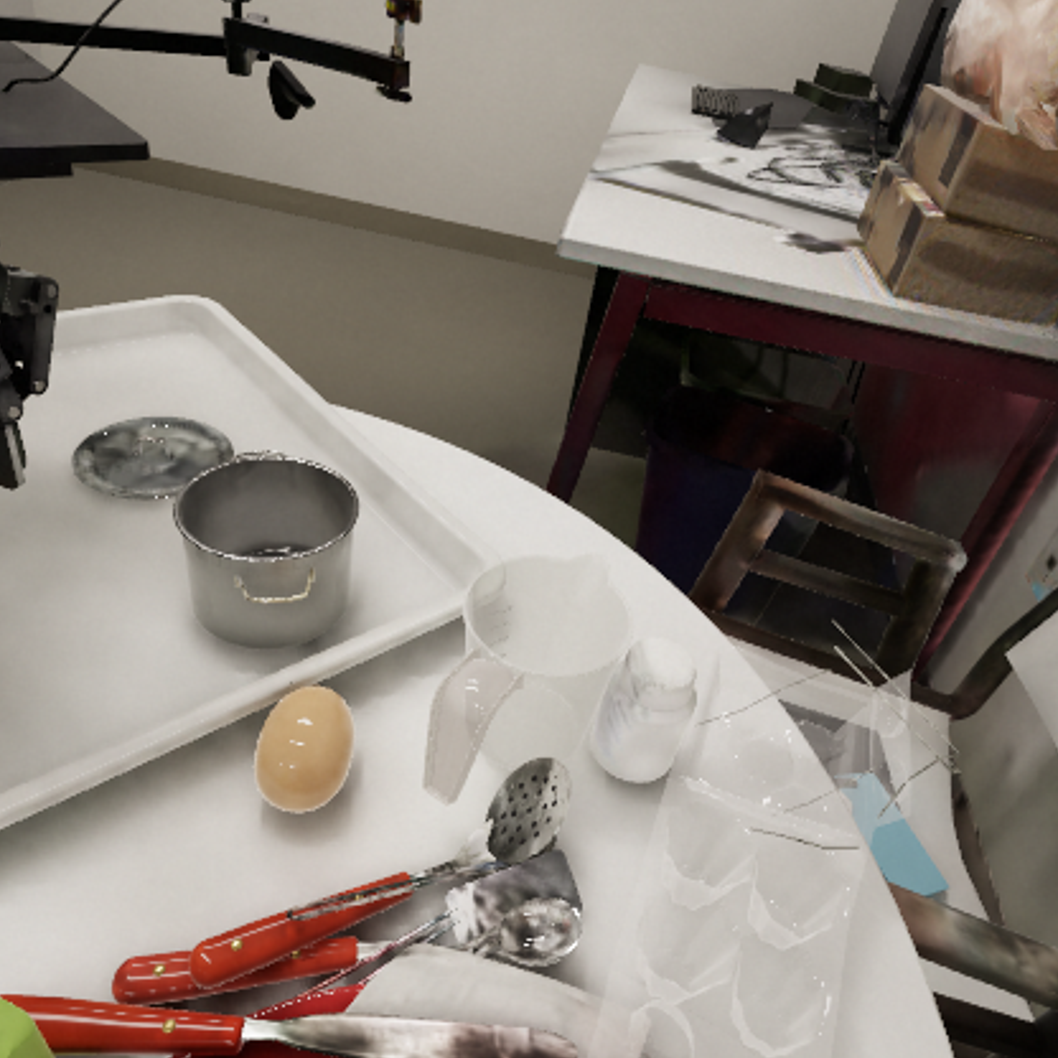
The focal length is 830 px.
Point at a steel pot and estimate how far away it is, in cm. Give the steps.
Location: (288, 527)
Endpoints: (265, 450), (265, 647)
Apparent size = 647 - 450 = 197 px
Physical size ≈ 11.6 cm
Depth = focal length · physical size / apparent size = 830 · 11.6 / 197 = 48.9 cm
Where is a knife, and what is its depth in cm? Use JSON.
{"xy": [456, 1051], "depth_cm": 29.2}
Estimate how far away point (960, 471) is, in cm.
157.3
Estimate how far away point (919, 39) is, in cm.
170.9
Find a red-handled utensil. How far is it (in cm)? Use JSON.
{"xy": [151, 977], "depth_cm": 31.2}
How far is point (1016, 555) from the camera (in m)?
1.31
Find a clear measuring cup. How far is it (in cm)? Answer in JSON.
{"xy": [558, 685], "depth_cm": 37.5}
